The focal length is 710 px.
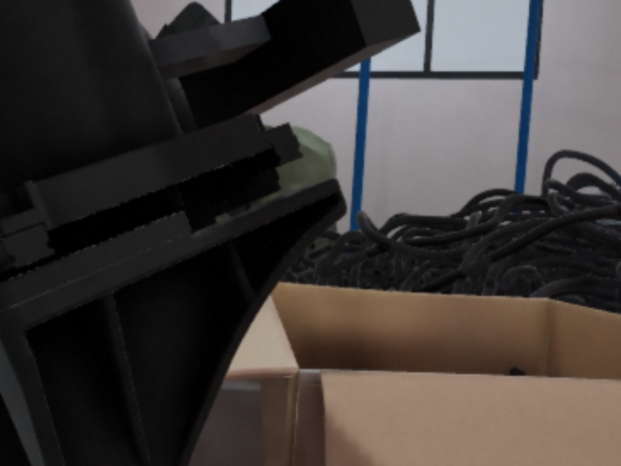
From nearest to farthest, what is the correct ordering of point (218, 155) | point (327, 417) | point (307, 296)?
point (218, 155)
point (327, 417)
point (307, 296)

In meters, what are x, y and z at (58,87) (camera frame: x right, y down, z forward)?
(-0.059, -0.034, 0.165)

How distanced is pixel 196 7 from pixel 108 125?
0.711 metres

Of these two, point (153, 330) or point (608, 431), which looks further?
point (608, 431)

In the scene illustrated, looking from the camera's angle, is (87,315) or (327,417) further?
(327,417)

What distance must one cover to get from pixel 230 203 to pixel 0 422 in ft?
0.290

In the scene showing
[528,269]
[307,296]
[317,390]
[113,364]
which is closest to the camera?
[113,364]

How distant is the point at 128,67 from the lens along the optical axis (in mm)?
177

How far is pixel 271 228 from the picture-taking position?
0.655 ft

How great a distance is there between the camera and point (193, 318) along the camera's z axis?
0.180m

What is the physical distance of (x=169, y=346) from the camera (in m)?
0.174

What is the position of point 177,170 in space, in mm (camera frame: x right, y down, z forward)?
(-32, -15, 170)

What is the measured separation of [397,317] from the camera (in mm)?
791

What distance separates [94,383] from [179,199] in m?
0.051

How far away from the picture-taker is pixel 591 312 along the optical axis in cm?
72.3

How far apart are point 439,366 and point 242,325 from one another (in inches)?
25.62

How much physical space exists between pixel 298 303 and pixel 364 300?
7.2cm

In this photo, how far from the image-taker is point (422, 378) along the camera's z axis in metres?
0.331

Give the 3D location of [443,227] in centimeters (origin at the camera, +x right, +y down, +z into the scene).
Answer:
(24.3, -0.8, 137.7)

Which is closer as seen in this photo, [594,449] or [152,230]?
[152,230]

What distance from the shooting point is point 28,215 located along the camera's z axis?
0.454 feet

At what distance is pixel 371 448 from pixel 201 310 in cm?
14.3

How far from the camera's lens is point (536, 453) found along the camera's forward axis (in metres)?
0.303
